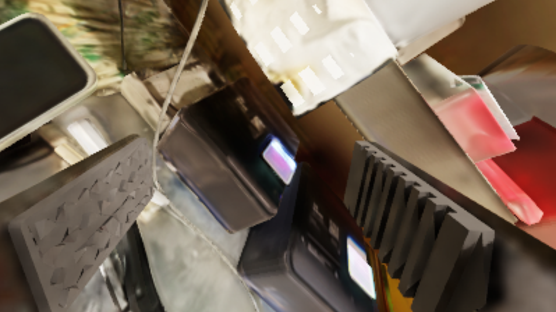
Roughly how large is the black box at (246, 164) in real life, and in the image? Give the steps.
Physical size ≈ 17.0 cm
Edge pixels: (191, 102), (279, 201)
Apparent size = √((279 - 191)² + (201 - 102)²) = 132 px
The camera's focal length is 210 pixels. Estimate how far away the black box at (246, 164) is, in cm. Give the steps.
Depth = focal length × physical size / apparent size = 210 × 17.0 / 132 = 27.0 cm
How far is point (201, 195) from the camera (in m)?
0.297
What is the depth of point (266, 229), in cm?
30.1
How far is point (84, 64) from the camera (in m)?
0.171
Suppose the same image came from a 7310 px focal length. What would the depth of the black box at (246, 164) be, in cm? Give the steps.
Depth = focal length × physical size / apparent size = 7310 × 17.0 / 132 = 941.4 cm
